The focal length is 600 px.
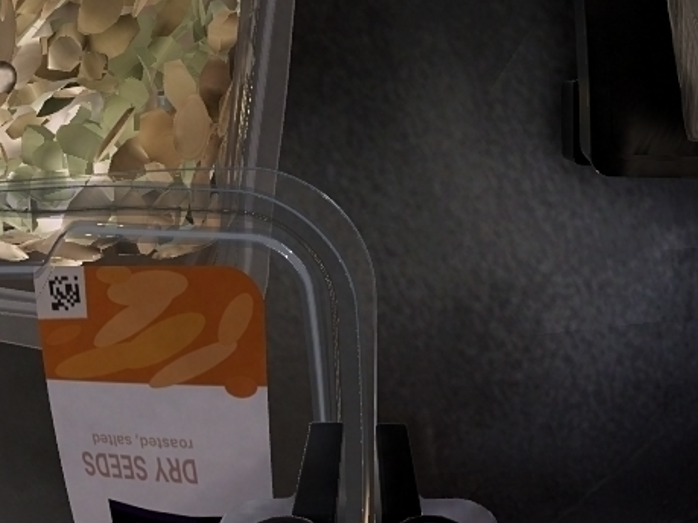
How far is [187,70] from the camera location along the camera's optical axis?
15.3cm

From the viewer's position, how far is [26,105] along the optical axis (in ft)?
0.56

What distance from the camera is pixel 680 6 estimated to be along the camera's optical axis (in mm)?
129

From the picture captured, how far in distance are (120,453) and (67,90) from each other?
105 millimetres

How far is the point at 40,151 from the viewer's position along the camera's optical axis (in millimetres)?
164

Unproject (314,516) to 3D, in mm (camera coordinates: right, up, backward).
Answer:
(-6, -39, -86)

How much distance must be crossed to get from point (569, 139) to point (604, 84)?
0.03 meters

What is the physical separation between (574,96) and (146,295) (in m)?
0.13

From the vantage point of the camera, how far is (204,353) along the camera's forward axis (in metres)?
0.12

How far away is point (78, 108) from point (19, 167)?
0.085 ft

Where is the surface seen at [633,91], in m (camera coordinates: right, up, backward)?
(0.079, 0.048, -0.152)

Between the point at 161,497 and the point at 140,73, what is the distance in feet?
0.37

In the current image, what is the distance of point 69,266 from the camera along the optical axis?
0.12m

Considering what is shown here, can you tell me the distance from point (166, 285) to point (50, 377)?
3.7cm

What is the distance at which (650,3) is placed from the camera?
148 mm

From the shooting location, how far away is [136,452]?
122mm

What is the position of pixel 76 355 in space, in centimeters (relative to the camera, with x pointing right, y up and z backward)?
(-5.8, -2.0, -11.9)

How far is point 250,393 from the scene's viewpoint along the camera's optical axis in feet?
0.39
